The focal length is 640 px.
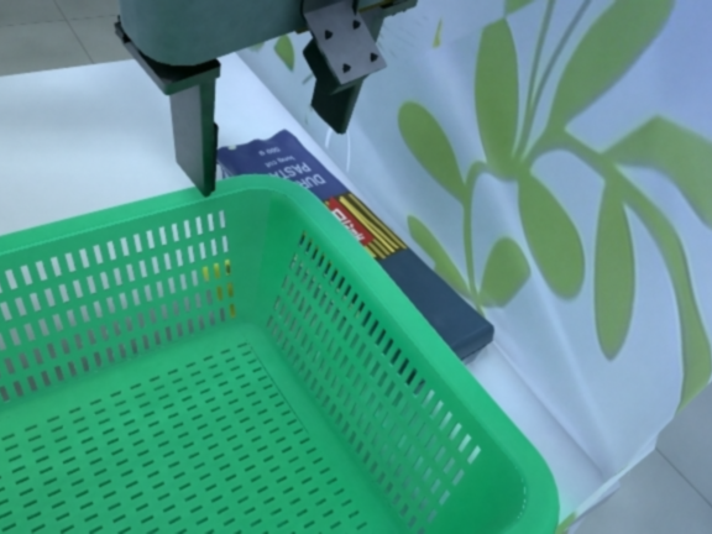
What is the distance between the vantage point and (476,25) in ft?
1.335

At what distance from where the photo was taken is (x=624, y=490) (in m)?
1.245

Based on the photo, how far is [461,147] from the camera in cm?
45.1

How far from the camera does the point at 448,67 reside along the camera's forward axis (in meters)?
0.439

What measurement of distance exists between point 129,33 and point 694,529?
1.336 m

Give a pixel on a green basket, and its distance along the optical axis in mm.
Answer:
(268, 249), 415 mm

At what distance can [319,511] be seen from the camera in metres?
0.360

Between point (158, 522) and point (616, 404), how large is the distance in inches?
10.66

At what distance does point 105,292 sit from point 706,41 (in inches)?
13.25

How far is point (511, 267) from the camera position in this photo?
1.441ft

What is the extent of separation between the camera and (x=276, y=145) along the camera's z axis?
542 millimetres

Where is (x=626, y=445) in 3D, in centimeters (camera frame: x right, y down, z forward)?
(16.3, 10.8, 38.4)

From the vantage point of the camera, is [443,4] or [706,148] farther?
[443,4]

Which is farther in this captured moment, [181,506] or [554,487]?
[181,506]

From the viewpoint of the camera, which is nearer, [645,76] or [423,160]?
[645,76]

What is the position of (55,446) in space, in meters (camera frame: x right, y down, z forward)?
(-0.170, 0.102, 0.364)

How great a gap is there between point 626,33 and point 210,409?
0.314 meters

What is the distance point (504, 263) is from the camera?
44.4 centimetres
